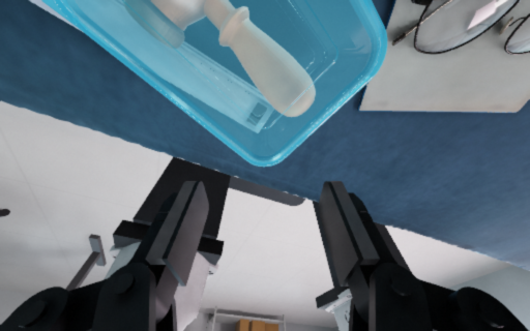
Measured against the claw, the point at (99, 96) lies left.
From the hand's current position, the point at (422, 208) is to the right.
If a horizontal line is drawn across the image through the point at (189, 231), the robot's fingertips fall above it.
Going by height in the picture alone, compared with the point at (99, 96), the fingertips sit lower.
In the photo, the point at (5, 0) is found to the left of the gripper.
